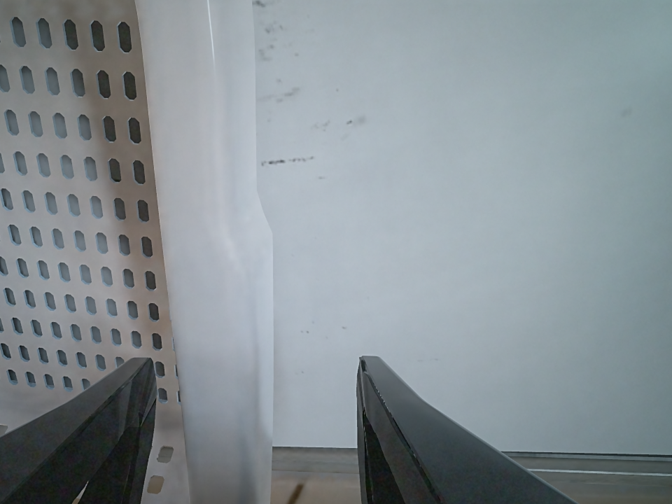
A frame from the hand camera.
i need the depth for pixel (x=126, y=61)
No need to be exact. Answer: 7 inches
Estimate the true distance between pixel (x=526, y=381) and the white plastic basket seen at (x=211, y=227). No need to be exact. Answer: 7 inches
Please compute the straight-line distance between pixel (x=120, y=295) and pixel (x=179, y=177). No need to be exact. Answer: 6 inches
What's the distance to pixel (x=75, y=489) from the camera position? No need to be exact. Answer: 3 inches
